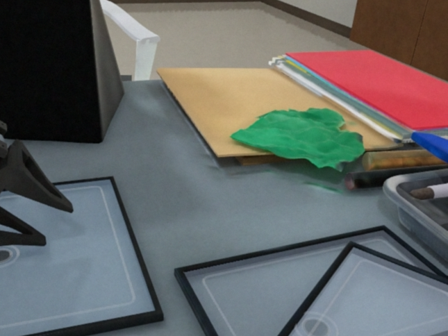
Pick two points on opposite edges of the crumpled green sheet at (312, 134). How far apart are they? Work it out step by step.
True size ≈ 15.0 cm
Opposite edges: (258, 119), (364, 149)
Apparent size = √((364 - 258)² + (149 - 119)²) = 110 px
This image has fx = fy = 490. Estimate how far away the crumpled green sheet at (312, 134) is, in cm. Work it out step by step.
Distance from the camera = focal length × true size / apparent size = 490 × 15.0 / 110 = 66.8 cm
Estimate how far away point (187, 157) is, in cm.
66.1
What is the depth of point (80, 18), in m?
0.603
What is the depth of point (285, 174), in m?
0.628
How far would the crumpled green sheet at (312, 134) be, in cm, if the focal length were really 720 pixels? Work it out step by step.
Distance from the camera = focal length × true size / apparent size = 720 × 15.0 / 110 = 98.2 cm
